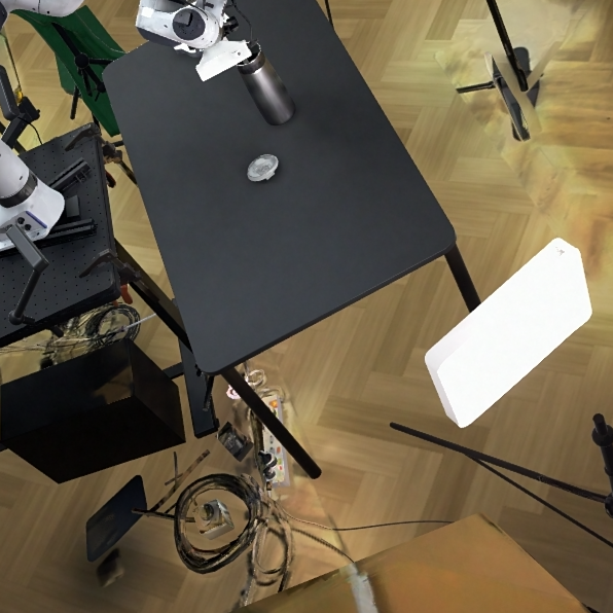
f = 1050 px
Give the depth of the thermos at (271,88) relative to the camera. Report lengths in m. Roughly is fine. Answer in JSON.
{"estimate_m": 2.7}
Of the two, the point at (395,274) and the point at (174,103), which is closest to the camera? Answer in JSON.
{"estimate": "point at (395,274)"}
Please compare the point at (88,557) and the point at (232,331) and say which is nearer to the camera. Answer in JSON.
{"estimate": "point at (232,331)"}
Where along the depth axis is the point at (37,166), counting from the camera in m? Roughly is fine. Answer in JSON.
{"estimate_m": 3.0}
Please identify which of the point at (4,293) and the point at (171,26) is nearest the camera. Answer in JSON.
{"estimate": "point at (171,26)"}
